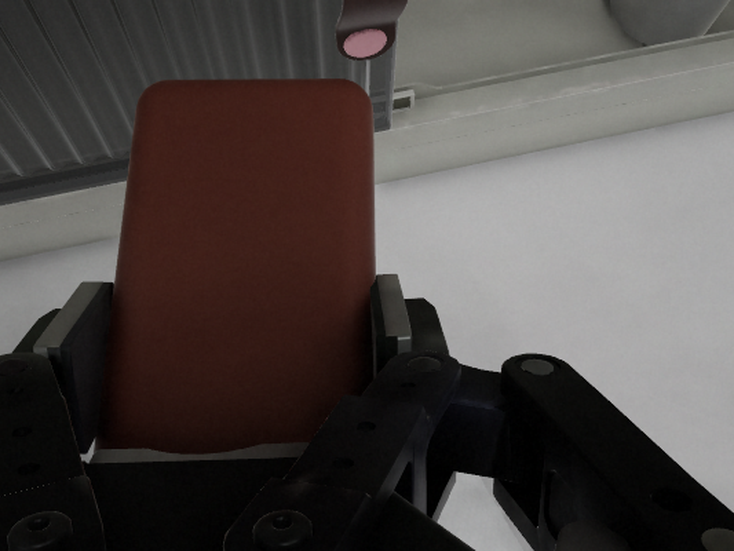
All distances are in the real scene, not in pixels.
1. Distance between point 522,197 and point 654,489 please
29.4 cm
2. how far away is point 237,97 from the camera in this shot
19.0 cm
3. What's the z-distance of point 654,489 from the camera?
10.5 cm
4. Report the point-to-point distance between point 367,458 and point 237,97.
10.7 cm
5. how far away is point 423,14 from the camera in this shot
41.9 cm
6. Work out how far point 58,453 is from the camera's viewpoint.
10.9 cm
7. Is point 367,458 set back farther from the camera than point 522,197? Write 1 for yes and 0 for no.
0
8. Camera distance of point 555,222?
38.6 cm
